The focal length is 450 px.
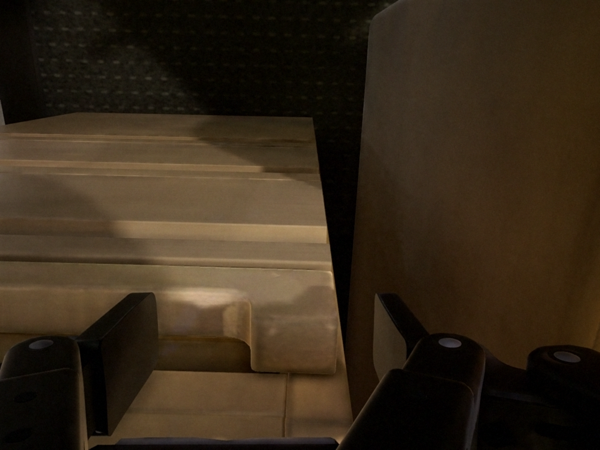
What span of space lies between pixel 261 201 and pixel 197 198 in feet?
0.122

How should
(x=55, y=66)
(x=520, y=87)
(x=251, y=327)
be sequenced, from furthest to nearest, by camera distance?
(x=55, y=66) > (x=520, y=87) > (x=251, y=327)

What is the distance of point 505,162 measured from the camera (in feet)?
0.693

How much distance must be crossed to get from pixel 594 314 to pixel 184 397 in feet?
0.452

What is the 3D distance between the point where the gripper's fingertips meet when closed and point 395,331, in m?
0.047

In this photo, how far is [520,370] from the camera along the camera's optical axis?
0.086 metres

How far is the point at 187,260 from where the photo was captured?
0.576 feet

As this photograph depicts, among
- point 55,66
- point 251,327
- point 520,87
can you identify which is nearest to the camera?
point 251,327

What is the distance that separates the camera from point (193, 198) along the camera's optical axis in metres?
0.255

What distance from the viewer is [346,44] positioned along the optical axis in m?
0.758

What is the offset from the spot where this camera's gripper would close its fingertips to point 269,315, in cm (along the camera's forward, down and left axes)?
(0.1, -0.1, -0.1)

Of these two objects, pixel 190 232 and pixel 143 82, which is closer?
pixel 190 232

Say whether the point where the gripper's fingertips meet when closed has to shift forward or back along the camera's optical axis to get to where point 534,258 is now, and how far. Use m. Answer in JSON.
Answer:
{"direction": "forward", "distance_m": 0.047}

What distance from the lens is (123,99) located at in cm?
79.2

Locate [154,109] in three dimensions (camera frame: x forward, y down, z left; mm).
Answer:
(797, -206, 259)

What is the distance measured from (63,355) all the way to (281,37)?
75.8 centimetres

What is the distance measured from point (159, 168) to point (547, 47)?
0.272m

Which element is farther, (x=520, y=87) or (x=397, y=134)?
(x=397, y=134)

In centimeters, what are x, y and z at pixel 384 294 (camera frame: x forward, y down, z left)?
(12.5, 1.9, -2.4)

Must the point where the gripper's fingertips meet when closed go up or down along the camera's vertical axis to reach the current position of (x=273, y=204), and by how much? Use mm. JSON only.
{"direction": "up", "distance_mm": 40}

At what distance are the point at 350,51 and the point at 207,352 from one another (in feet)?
2.300

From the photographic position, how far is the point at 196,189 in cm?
27.5

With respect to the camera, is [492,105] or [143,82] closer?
[492,105]

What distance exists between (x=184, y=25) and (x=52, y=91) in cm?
26.6

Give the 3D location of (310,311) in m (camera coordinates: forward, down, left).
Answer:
(0.139, 0.027, -0.003)

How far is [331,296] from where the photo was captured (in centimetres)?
14.9

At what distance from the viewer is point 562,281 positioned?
16.2cm
